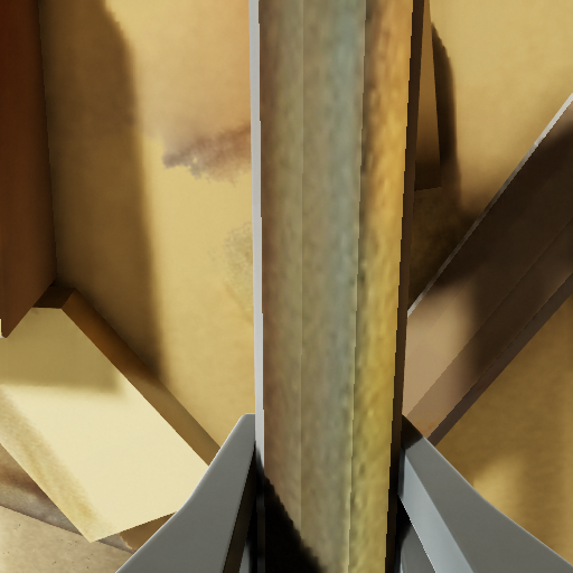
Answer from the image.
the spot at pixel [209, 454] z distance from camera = 9.2 in
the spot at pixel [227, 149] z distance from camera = 7.4 in
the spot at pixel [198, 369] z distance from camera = 8.9 in
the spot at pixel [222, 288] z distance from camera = 8.3 in
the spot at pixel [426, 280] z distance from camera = 8.1 in
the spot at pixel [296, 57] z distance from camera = 2.9 in
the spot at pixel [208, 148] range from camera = 7.4 in
